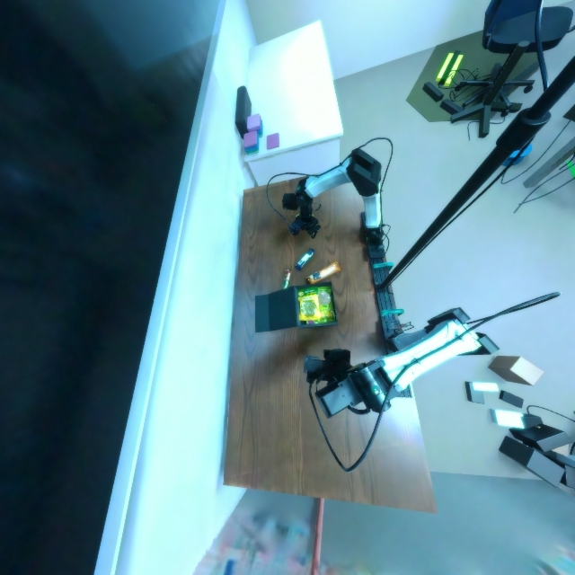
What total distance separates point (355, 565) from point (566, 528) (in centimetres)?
93.7

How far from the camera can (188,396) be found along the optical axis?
2.473ft

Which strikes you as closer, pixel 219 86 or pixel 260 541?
pixel 260 541

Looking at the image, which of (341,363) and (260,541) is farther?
(260,541)

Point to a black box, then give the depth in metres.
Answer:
(284, 300), 0.947 metres

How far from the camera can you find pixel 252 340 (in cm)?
97.6

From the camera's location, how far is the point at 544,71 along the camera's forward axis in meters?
0.226

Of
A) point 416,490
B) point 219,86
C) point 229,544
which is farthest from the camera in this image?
point 219,86

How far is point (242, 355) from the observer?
96.4cm

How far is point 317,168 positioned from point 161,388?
1749 millimetres

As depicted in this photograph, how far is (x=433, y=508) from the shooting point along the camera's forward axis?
0.643 meters

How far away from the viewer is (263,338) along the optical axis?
965 millimetres

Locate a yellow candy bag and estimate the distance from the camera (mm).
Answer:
[307, 310], 915 mm

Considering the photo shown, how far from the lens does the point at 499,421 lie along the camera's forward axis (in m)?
1.157

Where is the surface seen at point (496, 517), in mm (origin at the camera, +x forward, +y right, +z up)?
(860, 956, -1055)

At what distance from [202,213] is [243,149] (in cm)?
97.9

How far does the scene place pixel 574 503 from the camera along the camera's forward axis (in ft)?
3.010

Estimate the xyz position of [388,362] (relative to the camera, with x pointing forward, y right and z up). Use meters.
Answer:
(0.366, 0.197, -0.146)

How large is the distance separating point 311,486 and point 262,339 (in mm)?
605
